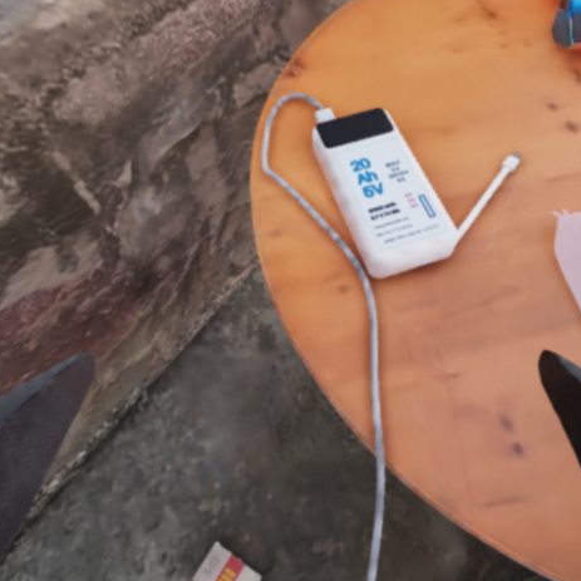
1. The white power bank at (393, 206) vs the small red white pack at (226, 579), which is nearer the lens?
white power bank
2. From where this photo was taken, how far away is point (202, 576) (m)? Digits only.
0.809
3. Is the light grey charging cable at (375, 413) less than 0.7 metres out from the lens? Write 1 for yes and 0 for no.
1
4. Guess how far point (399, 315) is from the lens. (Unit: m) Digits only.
0.373
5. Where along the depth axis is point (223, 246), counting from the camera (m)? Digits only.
0.926
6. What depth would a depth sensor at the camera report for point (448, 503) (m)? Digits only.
0.315
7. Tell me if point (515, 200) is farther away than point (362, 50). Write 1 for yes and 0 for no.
0
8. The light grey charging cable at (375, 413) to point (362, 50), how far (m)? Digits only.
0.374
